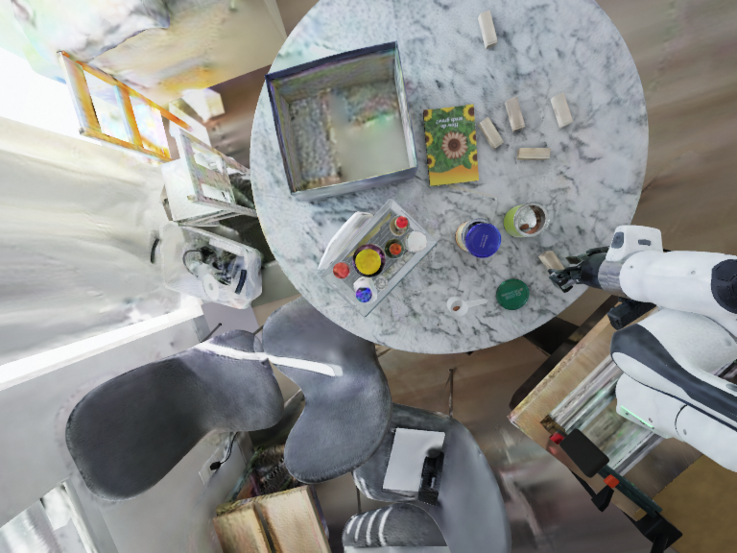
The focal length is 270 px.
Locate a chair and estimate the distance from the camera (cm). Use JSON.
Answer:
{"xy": [340, 402], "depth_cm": 104.5}

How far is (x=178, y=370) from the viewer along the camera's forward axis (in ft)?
3.684

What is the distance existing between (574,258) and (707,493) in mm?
887

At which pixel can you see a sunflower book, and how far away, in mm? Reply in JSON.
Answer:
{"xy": [443, 139], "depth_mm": 688}

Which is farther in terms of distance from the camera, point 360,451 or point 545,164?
point 360,451

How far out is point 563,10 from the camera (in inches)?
25.49

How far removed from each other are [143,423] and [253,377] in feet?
1.328

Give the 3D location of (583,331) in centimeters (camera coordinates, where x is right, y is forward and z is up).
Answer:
(67.0, 82.6, -17.2)

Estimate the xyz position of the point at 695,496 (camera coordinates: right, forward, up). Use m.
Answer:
(0.989, 0.804, -0.667)

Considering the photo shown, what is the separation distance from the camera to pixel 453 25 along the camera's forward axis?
2.185 ft

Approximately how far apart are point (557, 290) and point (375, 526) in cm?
127.2

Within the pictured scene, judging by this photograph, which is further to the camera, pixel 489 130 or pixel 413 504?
pixel 413 504

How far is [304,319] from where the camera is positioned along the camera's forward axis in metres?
1.087

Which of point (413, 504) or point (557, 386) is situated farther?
point (413, 504)

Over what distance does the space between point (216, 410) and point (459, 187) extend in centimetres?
131.0

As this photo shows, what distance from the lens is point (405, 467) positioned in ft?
3.668

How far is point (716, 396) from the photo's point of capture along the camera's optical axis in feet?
1.075

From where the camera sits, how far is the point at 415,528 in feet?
3.837

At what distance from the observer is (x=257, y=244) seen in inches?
59.71
